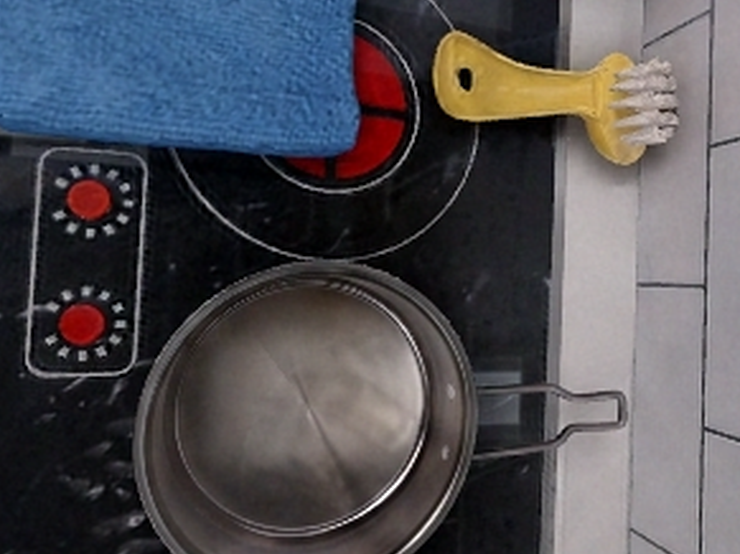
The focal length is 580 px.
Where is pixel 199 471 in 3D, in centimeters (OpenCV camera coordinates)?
(-5.2, 6.0, 18.7)

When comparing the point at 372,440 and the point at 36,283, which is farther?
the point at 372,440

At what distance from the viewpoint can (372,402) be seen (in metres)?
0.200

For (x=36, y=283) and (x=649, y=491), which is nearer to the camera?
(x=36, y=283)

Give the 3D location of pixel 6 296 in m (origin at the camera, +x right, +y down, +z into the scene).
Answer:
(-0.103, 0.005, 0.176)

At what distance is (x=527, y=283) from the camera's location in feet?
0.702

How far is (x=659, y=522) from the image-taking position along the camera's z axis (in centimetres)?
21.4

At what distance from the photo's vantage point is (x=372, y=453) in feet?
0.656

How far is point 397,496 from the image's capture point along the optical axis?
0.652 feet

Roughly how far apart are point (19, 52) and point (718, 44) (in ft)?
0.728

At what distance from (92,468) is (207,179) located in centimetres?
9.3

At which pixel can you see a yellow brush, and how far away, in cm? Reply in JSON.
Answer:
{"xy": [522, 92], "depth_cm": 20.8}

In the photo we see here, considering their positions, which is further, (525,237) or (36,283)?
(525,237)

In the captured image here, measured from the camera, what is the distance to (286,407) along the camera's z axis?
7.59 inches

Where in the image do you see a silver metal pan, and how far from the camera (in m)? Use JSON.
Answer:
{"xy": [334, 479], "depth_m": 0.197}

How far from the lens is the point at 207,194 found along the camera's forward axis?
0.616 ft

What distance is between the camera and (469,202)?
20.8cm

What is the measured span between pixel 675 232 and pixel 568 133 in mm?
56

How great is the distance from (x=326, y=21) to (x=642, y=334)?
167 millimetres
